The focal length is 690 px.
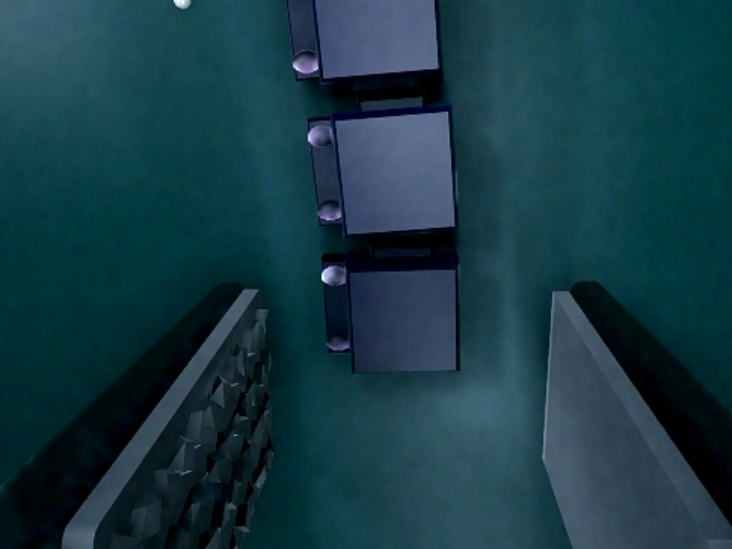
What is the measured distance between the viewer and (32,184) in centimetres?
9.9

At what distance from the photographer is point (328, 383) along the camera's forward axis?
10.6 centimetres

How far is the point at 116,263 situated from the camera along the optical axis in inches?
4.02

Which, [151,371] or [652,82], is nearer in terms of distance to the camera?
[151,371]

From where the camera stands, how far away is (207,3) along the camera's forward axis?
3.58 inches

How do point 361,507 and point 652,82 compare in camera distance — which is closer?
point 652,82

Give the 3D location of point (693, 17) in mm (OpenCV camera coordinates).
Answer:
(42, -33, 88)

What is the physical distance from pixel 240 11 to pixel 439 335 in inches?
1.95

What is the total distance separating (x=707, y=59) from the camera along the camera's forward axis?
0.292 ft

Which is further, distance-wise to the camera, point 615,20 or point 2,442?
point 2,442

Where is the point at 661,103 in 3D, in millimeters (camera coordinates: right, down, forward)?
(39, -23, 91)

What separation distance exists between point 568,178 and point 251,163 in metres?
0.044

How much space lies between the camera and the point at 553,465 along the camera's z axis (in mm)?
86

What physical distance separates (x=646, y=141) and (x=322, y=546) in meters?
0.081

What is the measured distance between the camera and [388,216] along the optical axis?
86 mm

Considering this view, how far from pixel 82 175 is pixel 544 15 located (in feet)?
0.217

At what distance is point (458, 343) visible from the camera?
0.299ft
